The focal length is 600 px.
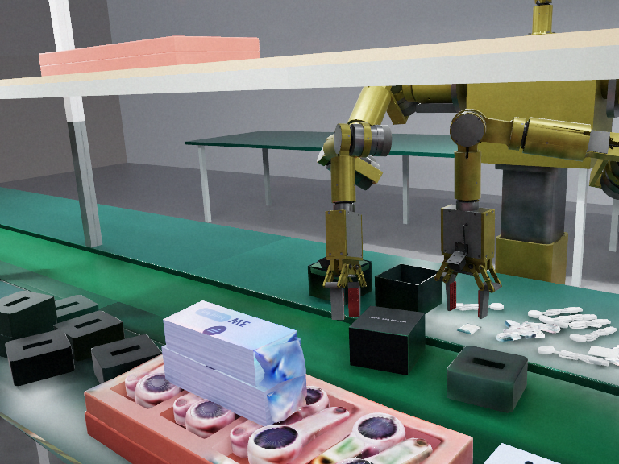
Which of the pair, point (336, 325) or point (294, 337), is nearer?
point (294, 337)

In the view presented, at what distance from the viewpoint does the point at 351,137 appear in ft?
3.797

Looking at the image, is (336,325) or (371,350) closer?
(371,350)

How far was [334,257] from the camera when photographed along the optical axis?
111.7 centimetres

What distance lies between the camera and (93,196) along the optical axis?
190.4 centimetres

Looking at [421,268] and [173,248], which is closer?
[421,268]

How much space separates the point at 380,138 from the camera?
116.2 centimetres

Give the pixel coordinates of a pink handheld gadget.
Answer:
[271,443]

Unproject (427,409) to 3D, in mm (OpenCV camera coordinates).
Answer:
(184, 277, 930)

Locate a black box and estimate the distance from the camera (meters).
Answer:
[387,342], 1.039 meters

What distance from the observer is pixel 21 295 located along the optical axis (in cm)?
124.8

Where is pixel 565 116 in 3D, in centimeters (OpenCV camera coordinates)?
(57.0, -25.8, 132.9)

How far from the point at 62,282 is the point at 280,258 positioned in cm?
60.1

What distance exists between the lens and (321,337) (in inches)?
47.42

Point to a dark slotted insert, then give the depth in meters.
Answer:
[490, 367], 0.948 meters

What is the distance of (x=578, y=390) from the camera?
0.963 m

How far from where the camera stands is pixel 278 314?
4.381 ft

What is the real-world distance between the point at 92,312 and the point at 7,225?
1.241m

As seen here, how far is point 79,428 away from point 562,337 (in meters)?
0.864

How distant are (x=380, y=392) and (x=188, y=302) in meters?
0.616
